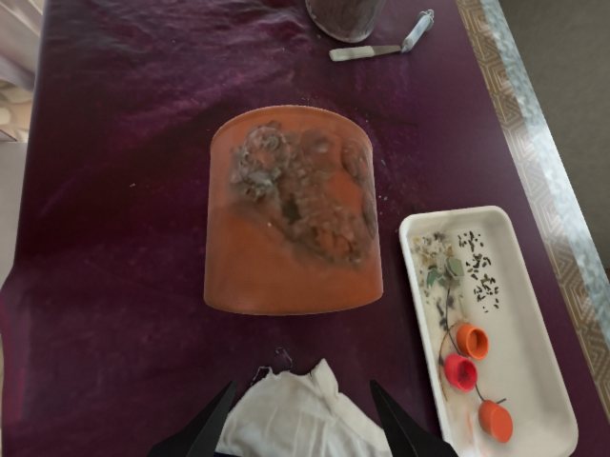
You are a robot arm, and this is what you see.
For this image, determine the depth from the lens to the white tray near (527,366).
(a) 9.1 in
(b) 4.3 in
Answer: (a)
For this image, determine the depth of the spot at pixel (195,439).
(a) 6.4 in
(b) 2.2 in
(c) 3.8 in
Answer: (b)
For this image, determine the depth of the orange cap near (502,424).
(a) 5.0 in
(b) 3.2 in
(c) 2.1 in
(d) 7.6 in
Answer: (d)
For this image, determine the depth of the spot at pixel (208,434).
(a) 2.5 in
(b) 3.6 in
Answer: (a)
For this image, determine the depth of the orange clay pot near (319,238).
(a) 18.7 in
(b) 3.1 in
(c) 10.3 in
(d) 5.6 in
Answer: (b)
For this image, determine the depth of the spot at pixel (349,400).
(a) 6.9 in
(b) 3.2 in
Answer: (a)
